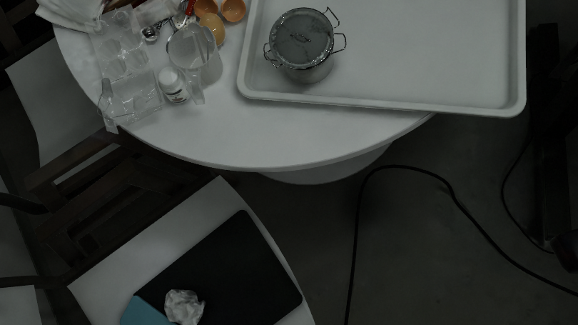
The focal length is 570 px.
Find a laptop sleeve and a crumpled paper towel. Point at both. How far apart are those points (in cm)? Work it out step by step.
Laptop sleeve: pixel (235, 290), depth: about 117.6 cm
Crumpled paper towel: pixel (187, 306), depth: about 116.5 cm
Offset across the image: about 10.2 cm
Depth offset = 117.6 - 116.5 = 1.1 cm
Straight-line distance = sqrt(offset across the image^2 + depth offset^2) = sqrt(10.2^2 + 1.1^2) = 10.3 cm
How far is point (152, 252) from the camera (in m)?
1.266
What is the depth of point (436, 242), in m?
1.531
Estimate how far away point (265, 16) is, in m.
1.023
